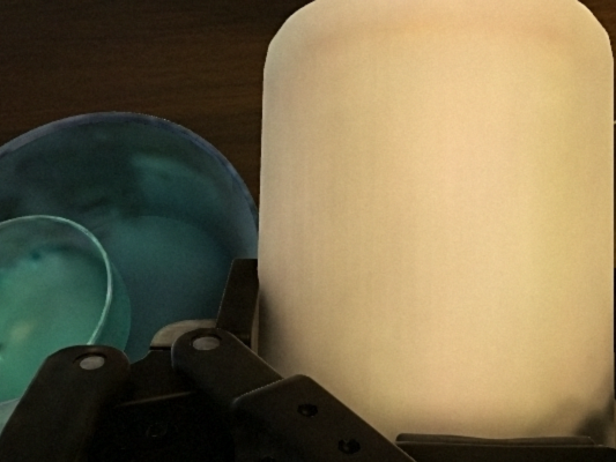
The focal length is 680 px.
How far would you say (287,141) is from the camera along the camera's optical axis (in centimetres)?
13.6

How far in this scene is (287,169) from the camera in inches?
5.31

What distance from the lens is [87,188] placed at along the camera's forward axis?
1.113ft

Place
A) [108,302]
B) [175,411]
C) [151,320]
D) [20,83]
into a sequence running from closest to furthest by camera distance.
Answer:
[175,411] → [108,302] → [151,320] → [20,83]

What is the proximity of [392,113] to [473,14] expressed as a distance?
2.3 cm

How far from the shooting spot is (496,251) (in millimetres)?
117

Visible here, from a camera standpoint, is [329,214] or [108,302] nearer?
[329,214]

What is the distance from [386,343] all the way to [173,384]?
0.037 metres

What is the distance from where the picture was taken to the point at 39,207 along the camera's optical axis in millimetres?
338

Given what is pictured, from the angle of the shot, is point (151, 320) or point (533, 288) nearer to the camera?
point (533, 288)

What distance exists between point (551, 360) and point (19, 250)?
0.274m

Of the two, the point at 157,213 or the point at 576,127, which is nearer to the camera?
the point at 576,127

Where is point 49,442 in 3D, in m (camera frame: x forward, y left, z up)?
(0.092, 0.035, -0.029)

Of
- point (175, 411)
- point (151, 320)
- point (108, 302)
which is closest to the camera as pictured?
point (175, 411)

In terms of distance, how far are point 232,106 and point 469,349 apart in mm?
284

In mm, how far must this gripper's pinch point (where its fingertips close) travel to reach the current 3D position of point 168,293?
192

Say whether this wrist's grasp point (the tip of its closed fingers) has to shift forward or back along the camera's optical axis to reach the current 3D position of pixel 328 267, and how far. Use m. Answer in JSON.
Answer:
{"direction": "back", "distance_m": 0.048}

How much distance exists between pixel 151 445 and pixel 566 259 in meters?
0.080

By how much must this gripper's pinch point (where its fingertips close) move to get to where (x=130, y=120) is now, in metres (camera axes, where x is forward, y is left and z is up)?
(0.134, 0.108, 0.063)

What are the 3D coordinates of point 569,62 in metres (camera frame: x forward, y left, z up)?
(0.124, -0.048, 0.031)

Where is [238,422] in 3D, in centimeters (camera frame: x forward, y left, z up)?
(9.8, 1.0, -2.8)

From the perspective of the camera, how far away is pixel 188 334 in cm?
11.9

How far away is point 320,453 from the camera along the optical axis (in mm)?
85

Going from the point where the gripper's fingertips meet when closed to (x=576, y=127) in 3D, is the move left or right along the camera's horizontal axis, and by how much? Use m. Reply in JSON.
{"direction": "right", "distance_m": 0.022}

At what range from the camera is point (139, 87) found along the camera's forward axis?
0.397 meters

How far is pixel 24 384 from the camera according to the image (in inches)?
12.73

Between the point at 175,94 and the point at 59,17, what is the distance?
4.39 inches
